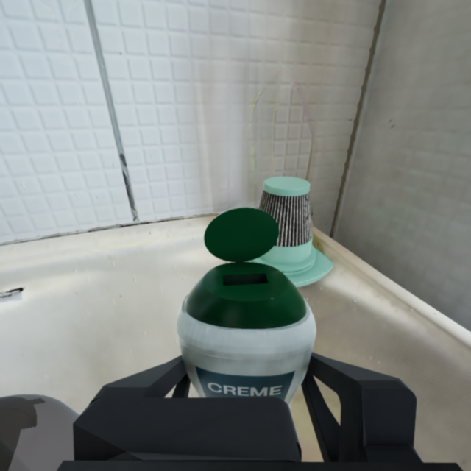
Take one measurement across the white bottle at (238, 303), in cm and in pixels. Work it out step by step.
True size: about 6.4 cm
Edges: (185, 297), (311, 312)
Size in pixels = sqrt((311 - 185)^2 + (312 - 297)^2) = 127 px
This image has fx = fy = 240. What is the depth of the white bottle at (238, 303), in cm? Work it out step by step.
Distance from the camera = focal length * true size / size in pixels = 240 * 6.4 / 127 = 12.1 cm
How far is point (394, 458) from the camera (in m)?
0.082
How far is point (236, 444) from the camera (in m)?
0.068
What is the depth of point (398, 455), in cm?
8.2
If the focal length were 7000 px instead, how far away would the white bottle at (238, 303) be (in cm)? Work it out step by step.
Distance from the camera = focal length * true size / size in pixels = 7000 * 6.4 / 127 = 352.8 cm
